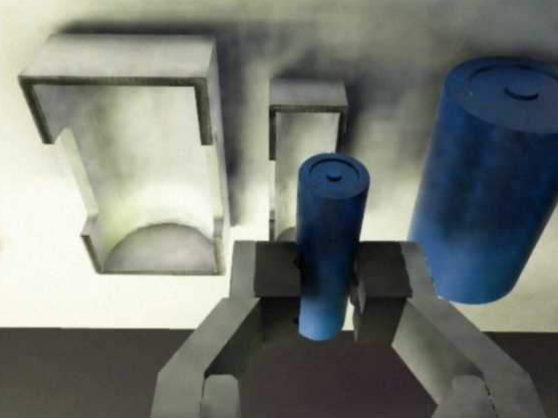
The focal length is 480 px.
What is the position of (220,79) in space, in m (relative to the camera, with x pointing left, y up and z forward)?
(0.015, 0.033, 0.122)

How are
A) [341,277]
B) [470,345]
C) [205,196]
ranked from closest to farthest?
[470,345], [341,277], [205,196]

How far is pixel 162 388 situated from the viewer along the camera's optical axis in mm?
81

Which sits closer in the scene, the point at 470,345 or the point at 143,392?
the point at 470,345

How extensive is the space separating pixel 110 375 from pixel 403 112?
0.200m

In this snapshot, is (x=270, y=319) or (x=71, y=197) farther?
(x=71, y=197)

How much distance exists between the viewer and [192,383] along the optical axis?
8.1 cm

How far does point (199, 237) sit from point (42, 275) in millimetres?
69

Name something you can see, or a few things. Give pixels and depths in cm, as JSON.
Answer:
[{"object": "thin blue cylinder", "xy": [328, 176], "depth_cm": 9.5}, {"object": "large blue cylinder", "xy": [509, 165], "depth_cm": 10.1}]

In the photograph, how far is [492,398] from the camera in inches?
3.15

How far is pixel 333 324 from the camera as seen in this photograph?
12.1cm

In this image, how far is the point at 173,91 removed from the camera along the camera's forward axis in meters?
0.121

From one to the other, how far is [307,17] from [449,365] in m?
0.081

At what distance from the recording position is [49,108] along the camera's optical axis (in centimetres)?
10.8

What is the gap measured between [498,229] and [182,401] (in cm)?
8.0

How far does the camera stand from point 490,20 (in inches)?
4.41

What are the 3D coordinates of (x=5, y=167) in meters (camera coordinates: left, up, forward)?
(0.081, 0.012, 0.142)

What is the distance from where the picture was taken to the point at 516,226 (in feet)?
0.369
